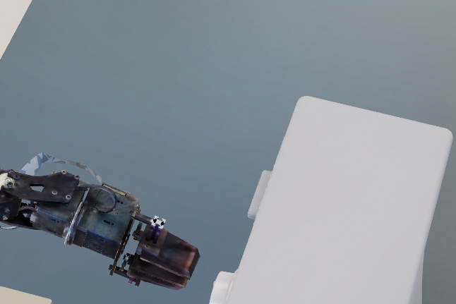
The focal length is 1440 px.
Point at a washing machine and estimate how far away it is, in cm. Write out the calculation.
Pixel: (322, 211)
Edges: (256, 216), (423, 255)
Size in pixels = √((423 − 256)² + (255 − 216)²) = 171 px
True size ≈ 13.4 cm
Distance from the camera = focal length × true size ÷ size in pixels = 1440 × 13.4 ÷ 171 = 112.8 cm
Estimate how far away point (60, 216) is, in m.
1.208
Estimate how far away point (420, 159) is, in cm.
118.2
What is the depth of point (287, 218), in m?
1.141
